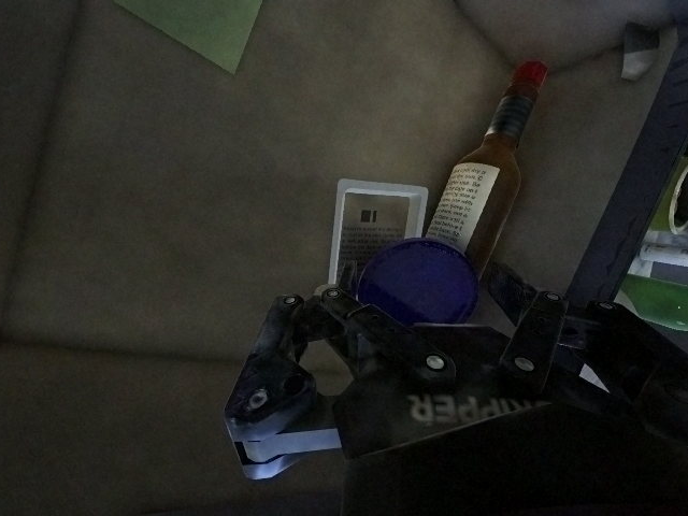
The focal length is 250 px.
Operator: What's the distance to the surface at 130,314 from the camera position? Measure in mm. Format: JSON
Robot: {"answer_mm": 160}
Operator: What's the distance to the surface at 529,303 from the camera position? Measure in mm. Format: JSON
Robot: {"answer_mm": 111}
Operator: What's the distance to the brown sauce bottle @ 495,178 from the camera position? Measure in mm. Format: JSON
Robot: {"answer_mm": 159}
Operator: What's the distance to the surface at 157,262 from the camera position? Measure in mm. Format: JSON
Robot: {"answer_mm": 158}
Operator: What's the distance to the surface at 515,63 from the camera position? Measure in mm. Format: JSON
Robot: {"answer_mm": 192}
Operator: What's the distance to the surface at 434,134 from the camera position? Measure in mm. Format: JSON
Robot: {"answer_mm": 190}
